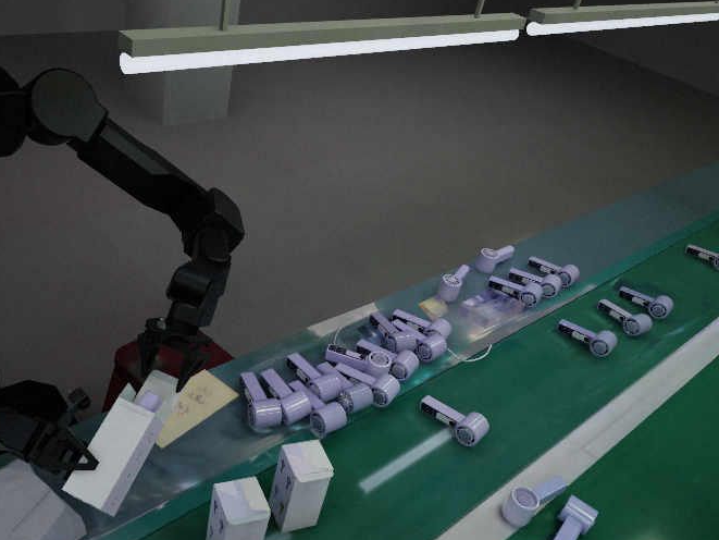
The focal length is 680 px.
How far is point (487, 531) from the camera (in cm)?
131.8
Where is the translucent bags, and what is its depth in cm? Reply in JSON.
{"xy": [26, 516], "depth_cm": 107.5}
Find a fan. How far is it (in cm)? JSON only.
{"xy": [433, 351], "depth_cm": 166.7}
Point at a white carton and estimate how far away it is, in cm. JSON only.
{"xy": [123, 456], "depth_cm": 105.1}
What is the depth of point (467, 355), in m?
1.752
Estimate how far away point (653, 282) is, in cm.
225.3
